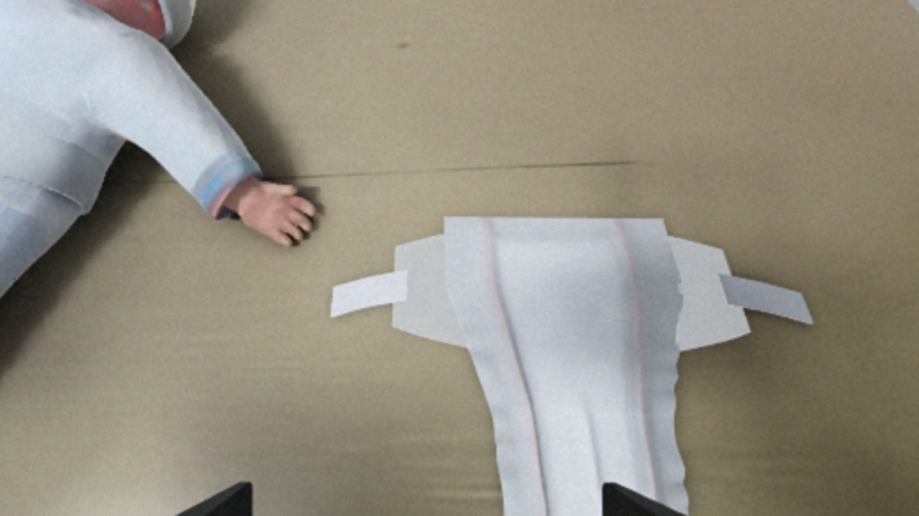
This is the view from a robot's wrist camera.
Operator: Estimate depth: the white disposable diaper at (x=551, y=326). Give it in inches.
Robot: 10.5
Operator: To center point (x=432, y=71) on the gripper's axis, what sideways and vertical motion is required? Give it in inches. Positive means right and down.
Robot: [0.6, -7.5]
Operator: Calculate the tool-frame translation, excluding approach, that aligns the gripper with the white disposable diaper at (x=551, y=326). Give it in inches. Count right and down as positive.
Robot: [3.6, 0.6]
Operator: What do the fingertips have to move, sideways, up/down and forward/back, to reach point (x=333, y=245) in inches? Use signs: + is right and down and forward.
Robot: [-2.5, -1.4, 8.4]
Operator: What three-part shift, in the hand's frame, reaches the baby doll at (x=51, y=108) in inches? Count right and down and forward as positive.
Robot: [-9.5, -5.1, 6.9]
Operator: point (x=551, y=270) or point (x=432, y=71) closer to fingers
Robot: point (x=551, y=270)
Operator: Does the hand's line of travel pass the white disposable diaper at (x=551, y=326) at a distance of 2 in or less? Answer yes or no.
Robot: no
